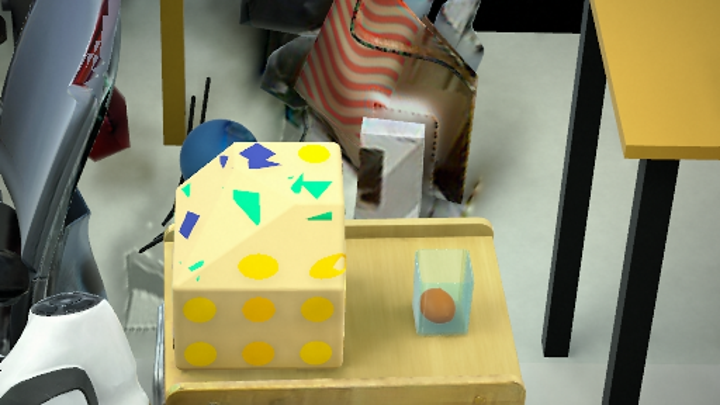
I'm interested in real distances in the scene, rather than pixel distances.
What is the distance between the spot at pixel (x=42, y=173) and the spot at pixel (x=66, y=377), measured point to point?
0.87 meters
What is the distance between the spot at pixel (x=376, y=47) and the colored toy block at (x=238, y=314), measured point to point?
1.86 meters
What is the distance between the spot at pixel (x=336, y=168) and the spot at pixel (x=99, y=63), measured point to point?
0.55 meters
